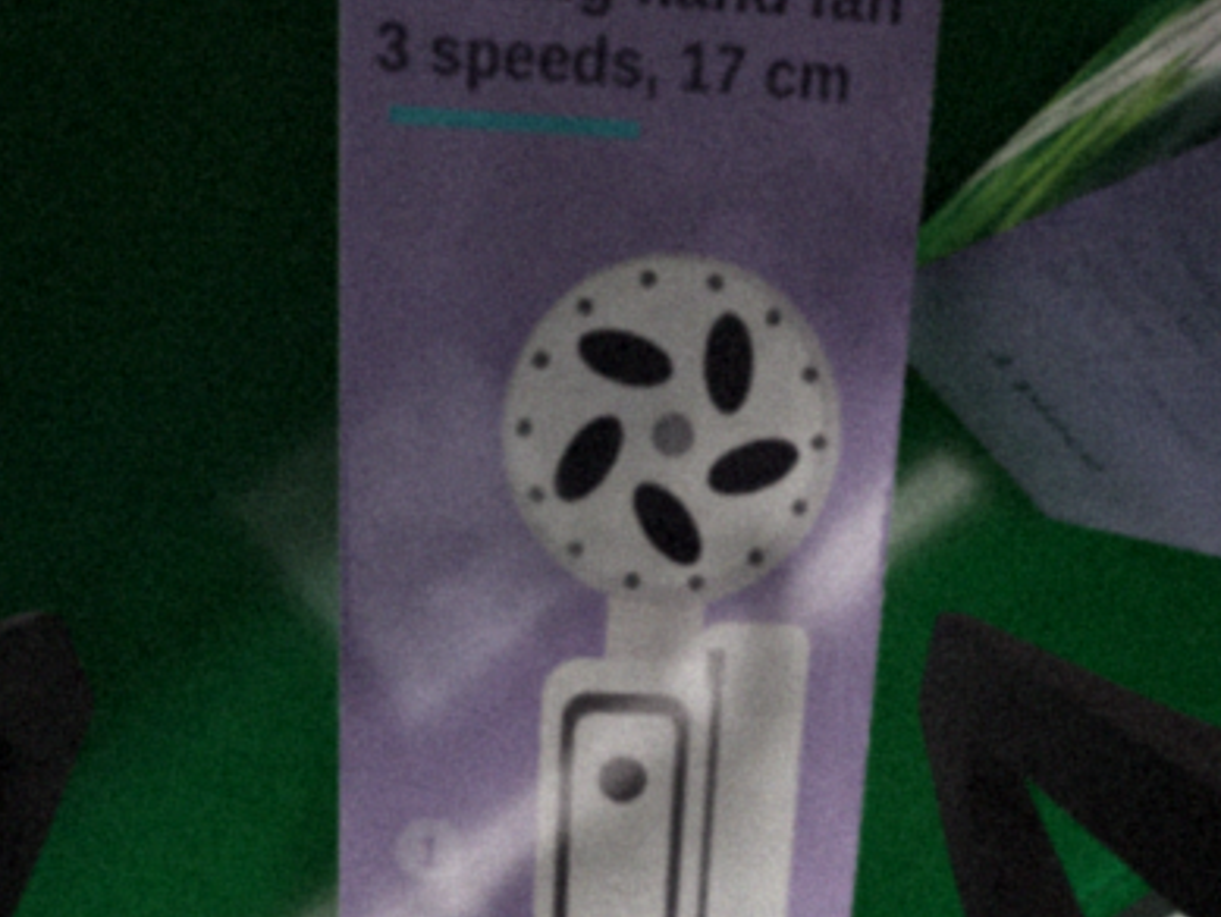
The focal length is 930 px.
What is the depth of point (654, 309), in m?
0.128
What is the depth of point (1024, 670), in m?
0.083
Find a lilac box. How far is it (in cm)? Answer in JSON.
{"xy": [645, 890], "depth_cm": 14.3}
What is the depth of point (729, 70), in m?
0.124
